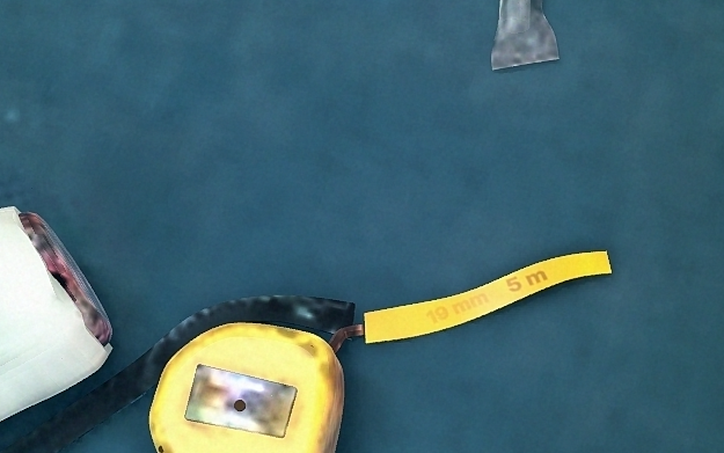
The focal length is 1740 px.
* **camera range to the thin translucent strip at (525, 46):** 62.9cm
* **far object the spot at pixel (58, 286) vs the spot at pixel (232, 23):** the spot at pixel (232, 23)
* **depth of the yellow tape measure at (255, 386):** 56.8cm
